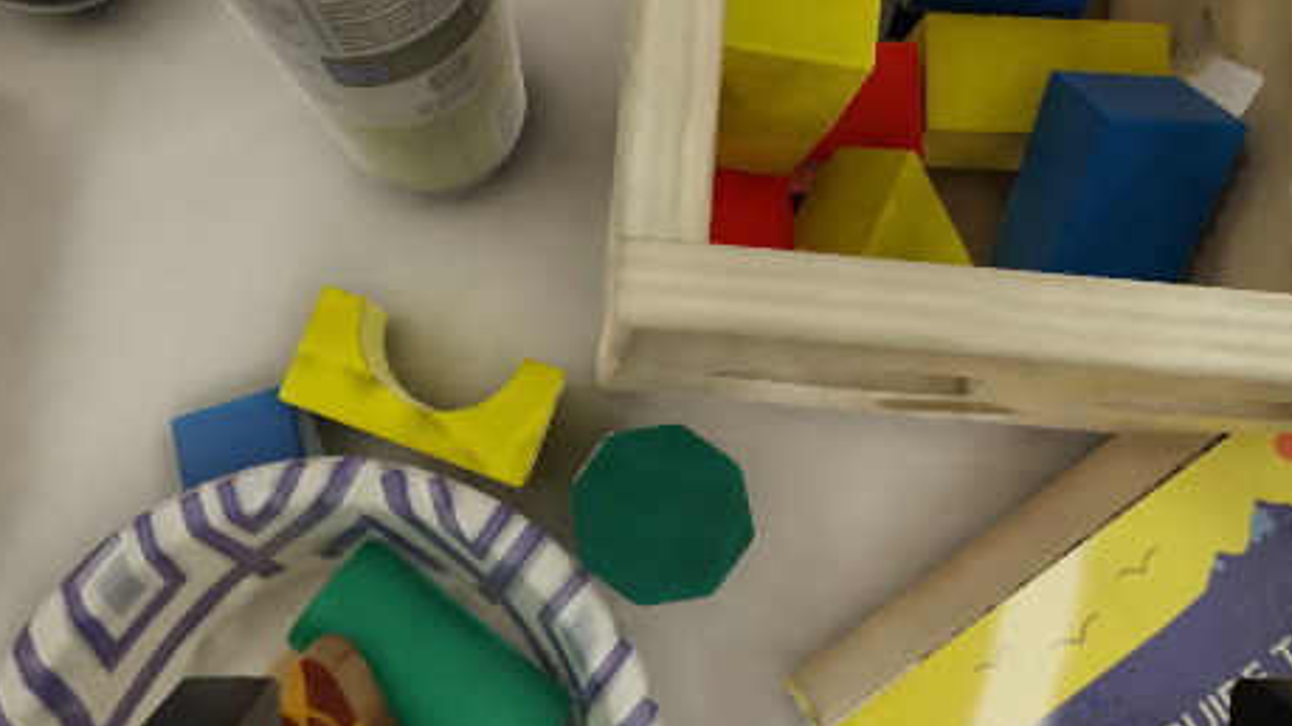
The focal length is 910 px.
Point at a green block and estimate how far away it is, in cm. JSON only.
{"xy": [640, 516], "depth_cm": 19.9}
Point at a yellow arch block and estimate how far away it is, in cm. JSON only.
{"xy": [502, 429], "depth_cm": 21.2}
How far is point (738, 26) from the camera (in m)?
0.15
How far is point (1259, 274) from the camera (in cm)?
18.3
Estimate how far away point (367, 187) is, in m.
0.25
